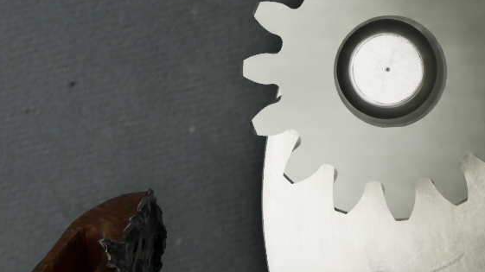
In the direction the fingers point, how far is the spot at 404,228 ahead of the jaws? Approximately 3 cm.
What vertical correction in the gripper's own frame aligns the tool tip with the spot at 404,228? Down: 2 cm.
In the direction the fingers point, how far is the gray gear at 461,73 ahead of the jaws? Approximately 2 cm.
